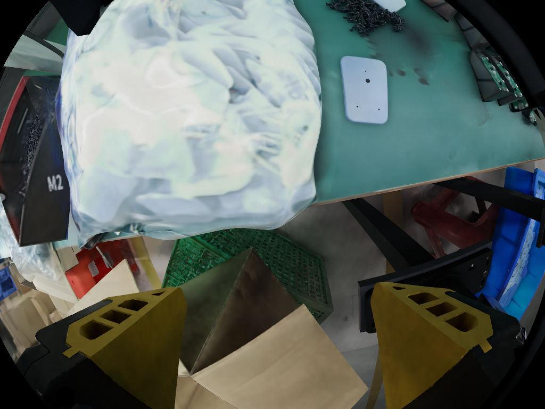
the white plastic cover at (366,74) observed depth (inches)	6
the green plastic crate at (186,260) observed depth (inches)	25
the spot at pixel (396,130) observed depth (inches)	7
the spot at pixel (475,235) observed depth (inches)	19
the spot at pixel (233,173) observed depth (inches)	6
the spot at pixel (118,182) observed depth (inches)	6
